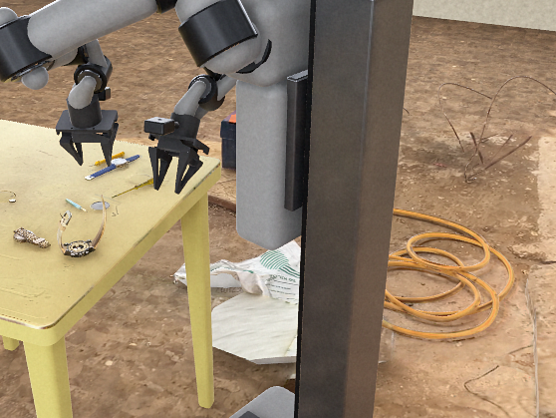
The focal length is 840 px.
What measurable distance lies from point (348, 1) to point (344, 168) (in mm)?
243

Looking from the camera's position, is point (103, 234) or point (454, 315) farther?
point (454, 315)

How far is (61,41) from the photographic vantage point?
1.117 m

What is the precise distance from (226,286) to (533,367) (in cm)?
93.0

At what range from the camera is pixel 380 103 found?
1.196 m

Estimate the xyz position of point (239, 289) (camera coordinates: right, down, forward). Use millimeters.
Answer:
(-119, 251, 2618)

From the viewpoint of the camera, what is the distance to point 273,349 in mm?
2259

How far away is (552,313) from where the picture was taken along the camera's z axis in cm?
247.8

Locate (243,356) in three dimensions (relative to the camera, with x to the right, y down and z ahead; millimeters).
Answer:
(-92, 393, 2241)

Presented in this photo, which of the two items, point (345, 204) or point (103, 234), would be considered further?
point (103, 234)

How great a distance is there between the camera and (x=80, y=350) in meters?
2.335

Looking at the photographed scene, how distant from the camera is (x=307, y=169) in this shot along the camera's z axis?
1.300 metres

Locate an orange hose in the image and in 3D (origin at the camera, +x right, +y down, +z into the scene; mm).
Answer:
(463, 276), at (585, 213, 2661)

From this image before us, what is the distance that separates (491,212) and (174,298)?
1250mm

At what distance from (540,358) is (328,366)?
1.089m

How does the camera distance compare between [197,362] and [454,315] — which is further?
[454,315]

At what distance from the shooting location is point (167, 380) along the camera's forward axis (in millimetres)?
2239

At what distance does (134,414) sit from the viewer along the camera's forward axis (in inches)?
83.77
